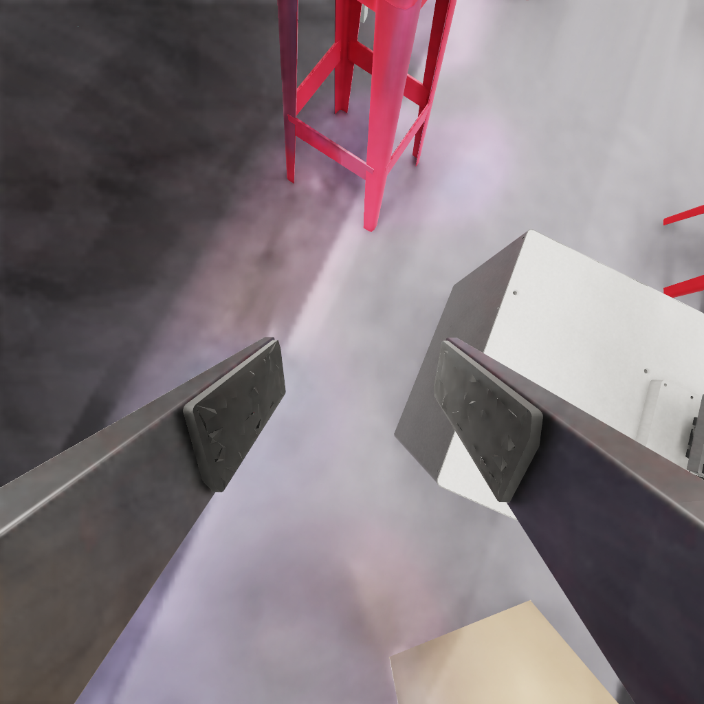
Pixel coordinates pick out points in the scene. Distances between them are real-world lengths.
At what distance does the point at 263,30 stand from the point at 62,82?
73.2 centimetres

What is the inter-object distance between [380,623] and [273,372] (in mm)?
988

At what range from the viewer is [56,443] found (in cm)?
59.7

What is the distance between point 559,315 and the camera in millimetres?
407

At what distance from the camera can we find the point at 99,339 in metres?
0.634

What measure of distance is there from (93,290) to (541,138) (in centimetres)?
175.5

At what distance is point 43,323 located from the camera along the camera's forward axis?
626mm

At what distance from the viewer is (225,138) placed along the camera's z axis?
0.731 meters

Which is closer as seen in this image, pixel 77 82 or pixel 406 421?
pixel 406 421

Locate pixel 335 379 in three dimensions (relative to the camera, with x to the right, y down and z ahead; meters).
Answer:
(-0.054, 0.093, 0.679)

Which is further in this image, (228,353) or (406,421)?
(228,353)

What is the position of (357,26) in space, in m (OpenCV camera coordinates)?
(0.016, -0.893, 0.558)

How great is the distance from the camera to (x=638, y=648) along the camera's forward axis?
0.078 feet

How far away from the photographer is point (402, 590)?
633 mm

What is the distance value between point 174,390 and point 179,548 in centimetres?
91.9

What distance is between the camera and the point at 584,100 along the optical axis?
0.879 meters

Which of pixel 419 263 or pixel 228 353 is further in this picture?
pixel 419 263
